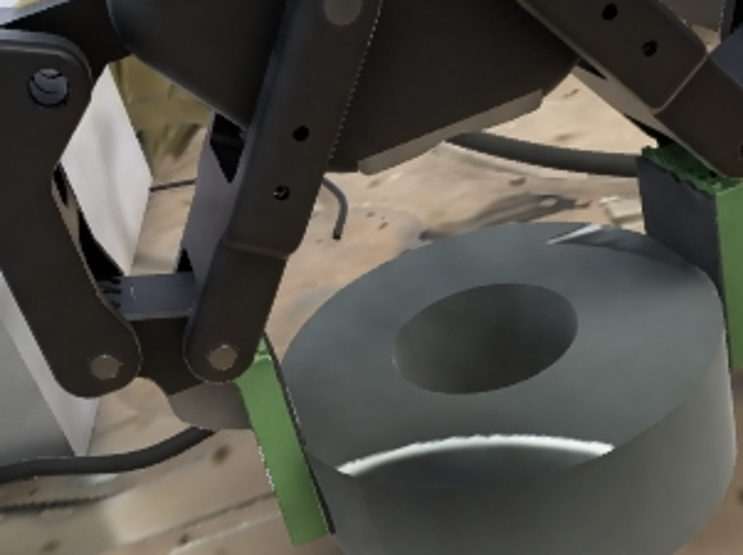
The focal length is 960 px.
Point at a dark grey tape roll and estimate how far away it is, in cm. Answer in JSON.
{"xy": [573, 437], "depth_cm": 14.8}
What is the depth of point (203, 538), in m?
0.22
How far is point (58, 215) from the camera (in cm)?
14.0
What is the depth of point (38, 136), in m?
0.13
